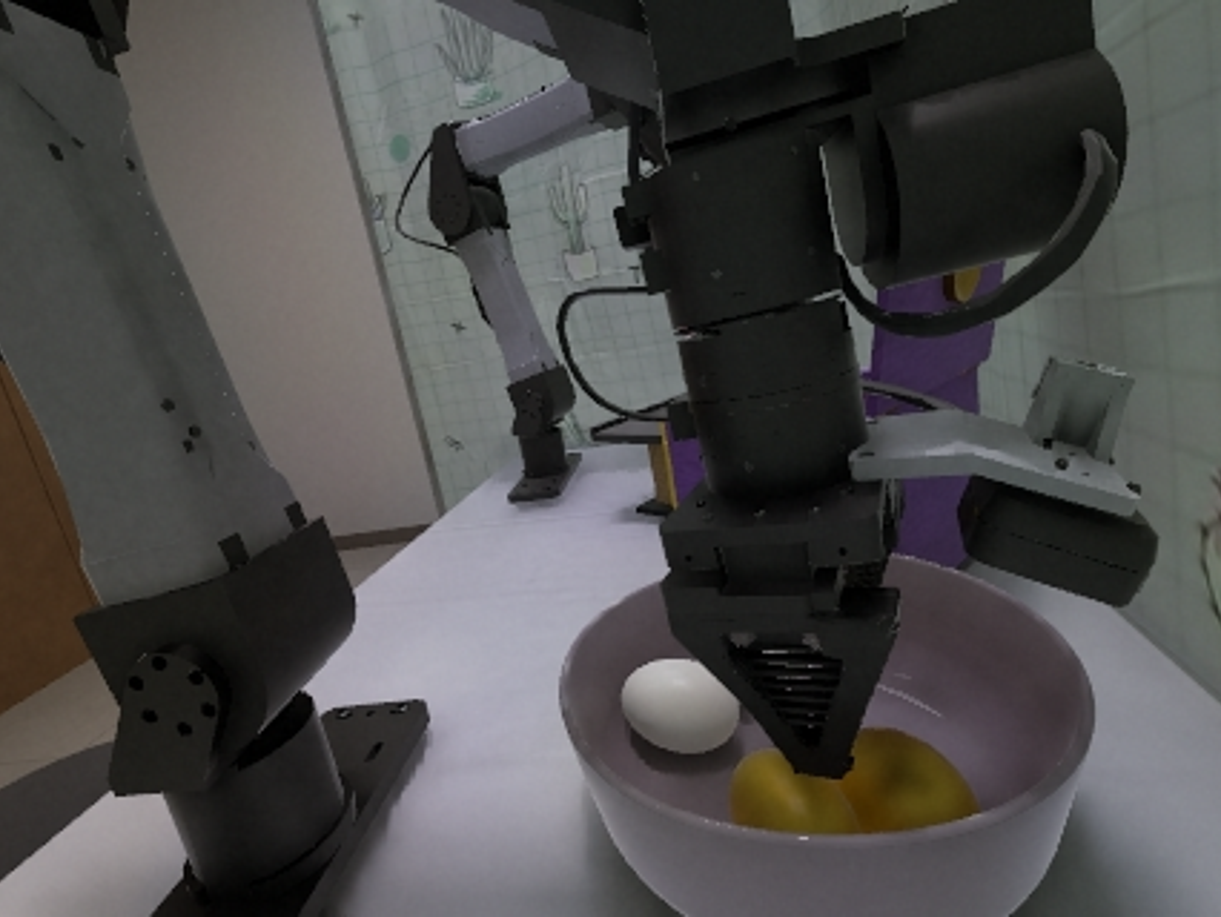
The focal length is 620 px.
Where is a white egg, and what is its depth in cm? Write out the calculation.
Location: (672, 717)
Edges: (640, 667), (717, 744)
Size in pixels = sqrt((717 - 640)^2 + (744 - 667)^2) = 109 px
True size: about 5.1 cm
Depth = focal length * true size / size in pixels = 620 * 5.1 / 109 = 29.0 cm
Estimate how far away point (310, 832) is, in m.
0.27
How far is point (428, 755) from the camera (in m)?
0.36
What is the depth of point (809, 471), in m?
0.19
